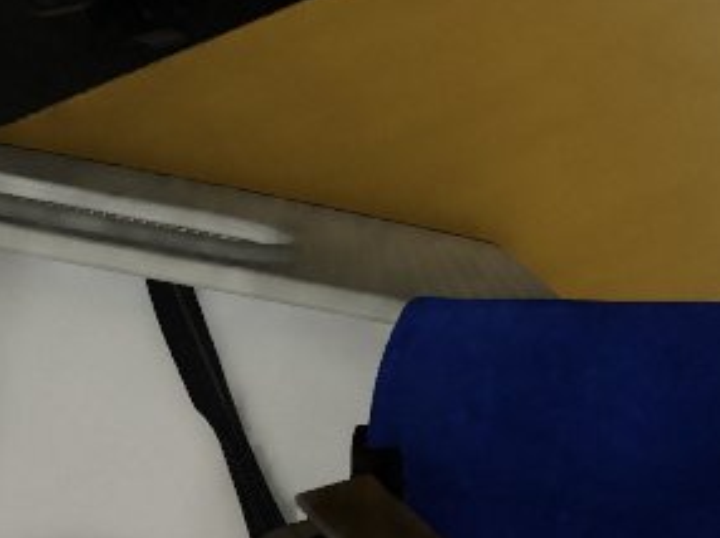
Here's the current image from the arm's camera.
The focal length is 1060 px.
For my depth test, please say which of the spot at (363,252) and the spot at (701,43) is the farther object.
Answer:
the spot at (701,43)
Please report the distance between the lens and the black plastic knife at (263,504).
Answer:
around 0.389 m
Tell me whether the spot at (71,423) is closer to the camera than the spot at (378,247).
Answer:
no
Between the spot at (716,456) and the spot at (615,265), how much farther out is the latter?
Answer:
around 0.229 m
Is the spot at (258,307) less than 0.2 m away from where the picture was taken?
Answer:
no
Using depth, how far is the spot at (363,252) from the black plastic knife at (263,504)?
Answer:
around 0.142 m
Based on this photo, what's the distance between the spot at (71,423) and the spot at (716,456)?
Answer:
around 0.284 m
